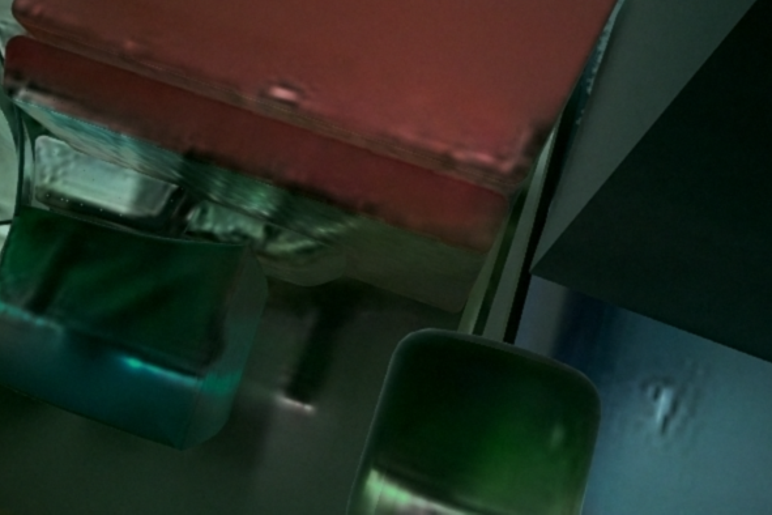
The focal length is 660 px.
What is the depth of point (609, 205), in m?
0.192
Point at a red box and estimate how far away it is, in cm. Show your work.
Location: (85, 106)
Endpoints: (5, 95), (487, 256)
Size in pixels = √((487 - 5)² + (256 - 95)²) = 508 px
Real size ≈ 21.7 cm
Depth = focal length · real size / size in pixels = 660 · 21.7 / 508 = 28.2 cm
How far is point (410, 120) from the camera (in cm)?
27.5
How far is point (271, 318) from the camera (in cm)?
42.2
